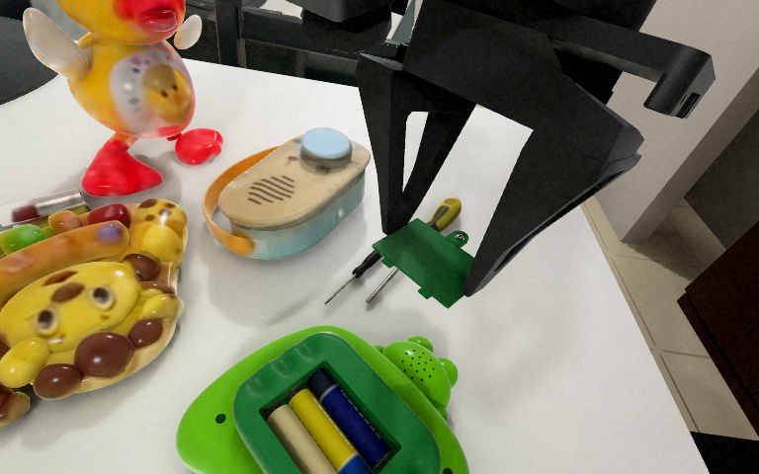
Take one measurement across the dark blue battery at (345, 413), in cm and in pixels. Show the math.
True span: about 4.3 cm
Edge pixels: (314, 373), (382, 461)
Span in the image = sqrt((382 - 314)^2 + (461 - 373)^2) = 111 px
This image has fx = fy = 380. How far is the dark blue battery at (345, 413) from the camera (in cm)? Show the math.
Depth = focal length * true span / span in the image = 380 * 4.3 / 111 = 14.7 cm
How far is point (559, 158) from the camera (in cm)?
9.9
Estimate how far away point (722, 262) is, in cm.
125.6
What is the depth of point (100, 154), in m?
0.32
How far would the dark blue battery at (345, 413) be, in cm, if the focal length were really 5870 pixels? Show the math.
Depth = focal length * true span / span in the image = 5870 * 4.3 / 111 = 227.4 cm
